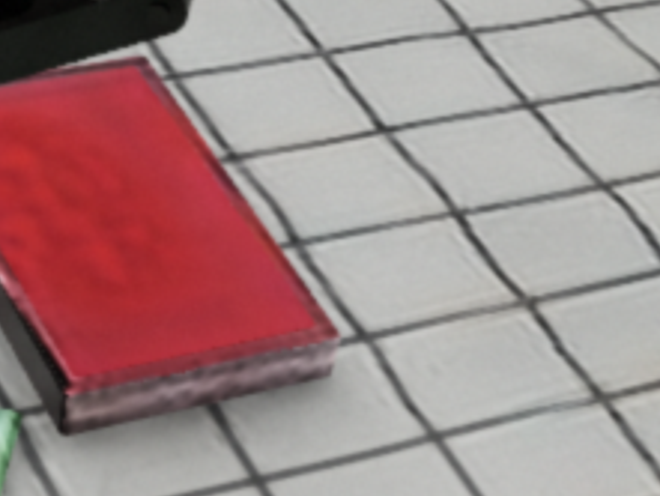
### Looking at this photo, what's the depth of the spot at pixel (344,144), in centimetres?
64.0 cm.

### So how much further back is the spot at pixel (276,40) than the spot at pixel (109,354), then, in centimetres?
13.7 cm.

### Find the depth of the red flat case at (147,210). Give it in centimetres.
58.1 cm.

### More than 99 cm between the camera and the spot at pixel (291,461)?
No.

